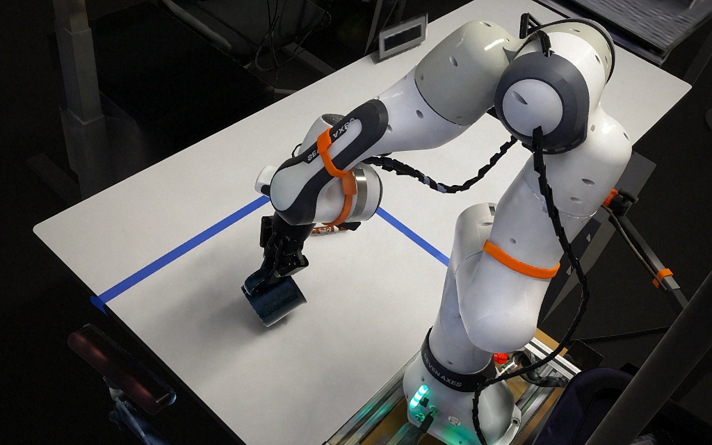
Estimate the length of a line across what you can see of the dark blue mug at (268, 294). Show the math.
Actual size ≈ 9.2 cm
Edge pixels: (252, 306), (293, 279)
Size in pixels = √((293 - 252)² + (306 - 279)²) = 49 px
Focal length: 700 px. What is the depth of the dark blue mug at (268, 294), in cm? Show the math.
Depth = focal length · actual size / size in pixels = 700 · 9.2 / 49 = 131.4 cm
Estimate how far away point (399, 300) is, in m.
1.48
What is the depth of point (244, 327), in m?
1.37
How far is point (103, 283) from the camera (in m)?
1.39
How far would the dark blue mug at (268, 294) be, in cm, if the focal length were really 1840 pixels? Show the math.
Depth = focal length · actual size / size in pixels = 1840 · 9.2 / 49 = 345.5 cm
